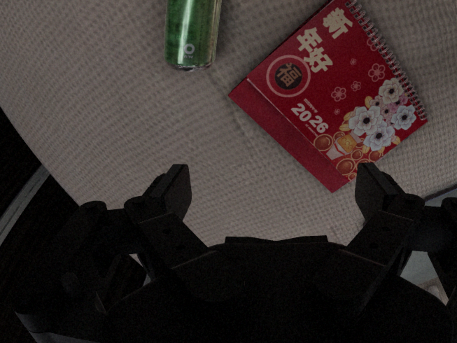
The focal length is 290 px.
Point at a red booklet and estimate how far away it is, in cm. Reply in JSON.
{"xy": [318, 73], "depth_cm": 31.6}
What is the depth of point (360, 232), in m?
0.075
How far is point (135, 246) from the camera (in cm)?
9.7
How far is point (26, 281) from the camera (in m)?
0.053
